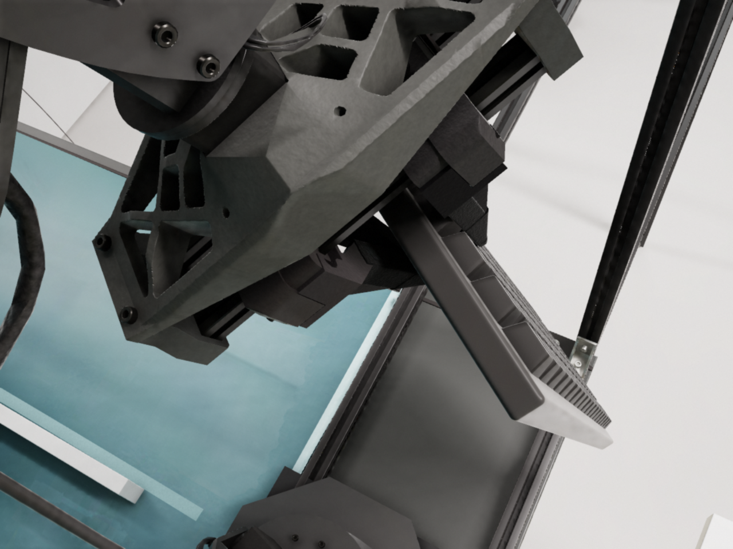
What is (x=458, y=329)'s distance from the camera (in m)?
0.23

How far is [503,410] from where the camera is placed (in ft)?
2.39

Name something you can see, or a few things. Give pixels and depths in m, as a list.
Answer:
- white board (78, 462): 0.707 m
- keyboard (507, 327): 0.241 m

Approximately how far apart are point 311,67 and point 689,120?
29.94 inches

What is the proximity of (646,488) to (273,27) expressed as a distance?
1378 mm

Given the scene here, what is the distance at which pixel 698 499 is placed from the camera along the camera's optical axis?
1.36 metres

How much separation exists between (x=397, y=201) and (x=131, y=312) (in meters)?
0.09

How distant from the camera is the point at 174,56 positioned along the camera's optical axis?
0.14m

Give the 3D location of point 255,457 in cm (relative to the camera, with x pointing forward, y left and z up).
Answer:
(73.2, 10.9, -17.9)

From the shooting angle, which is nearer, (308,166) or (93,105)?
(308,166)

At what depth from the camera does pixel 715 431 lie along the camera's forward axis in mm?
1411

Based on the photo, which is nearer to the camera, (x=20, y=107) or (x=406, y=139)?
(x=406, y=139)

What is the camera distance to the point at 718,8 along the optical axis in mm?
354

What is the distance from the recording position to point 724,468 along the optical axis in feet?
4.52

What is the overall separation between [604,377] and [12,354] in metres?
1.09

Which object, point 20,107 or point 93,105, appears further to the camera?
point 93,105

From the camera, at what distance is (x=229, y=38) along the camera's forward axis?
14.8 centimetres

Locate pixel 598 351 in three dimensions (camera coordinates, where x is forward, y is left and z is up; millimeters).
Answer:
(1515, -470, -157)
